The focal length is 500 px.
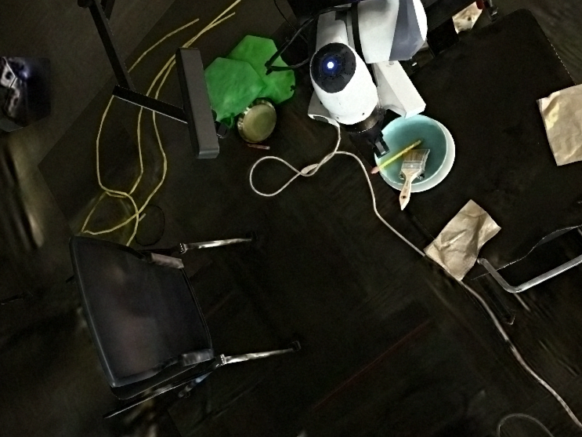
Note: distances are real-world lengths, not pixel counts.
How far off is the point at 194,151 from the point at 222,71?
1720 mm

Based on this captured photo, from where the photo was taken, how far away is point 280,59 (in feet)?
7.333

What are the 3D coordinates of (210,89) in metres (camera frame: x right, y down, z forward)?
(-0.384, -0.612, 2.344)

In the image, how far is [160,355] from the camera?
147.8 centimetres

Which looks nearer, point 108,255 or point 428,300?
point 108,255

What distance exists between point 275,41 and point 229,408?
1.661 metres

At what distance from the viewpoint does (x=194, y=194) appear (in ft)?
7.784

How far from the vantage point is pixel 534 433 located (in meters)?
1.665

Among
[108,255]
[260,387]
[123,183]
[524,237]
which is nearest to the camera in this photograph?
[524,237]

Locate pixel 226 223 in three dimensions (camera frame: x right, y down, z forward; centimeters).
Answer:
(-29.8, 2.2, 227.5)

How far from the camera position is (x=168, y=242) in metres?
2.401

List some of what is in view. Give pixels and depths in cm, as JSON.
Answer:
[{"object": "beige crumpled sheet", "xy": [460, 236], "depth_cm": 116.7}, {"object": "paintbrush", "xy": [408, 168], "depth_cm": 119.1}, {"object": "round metallic tin", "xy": [251, 121], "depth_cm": 229.0}, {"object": "black chair", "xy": [144, 339], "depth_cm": 144.5}]

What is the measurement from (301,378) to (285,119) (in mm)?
1116

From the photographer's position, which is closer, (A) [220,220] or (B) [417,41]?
(B) [417,41]

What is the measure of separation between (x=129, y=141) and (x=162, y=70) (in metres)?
0.408

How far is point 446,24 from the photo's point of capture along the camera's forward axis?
1.383 metres

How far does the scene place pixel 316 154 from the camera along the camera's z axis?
2134mm

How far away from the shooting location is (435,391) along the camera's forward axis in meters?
1.808
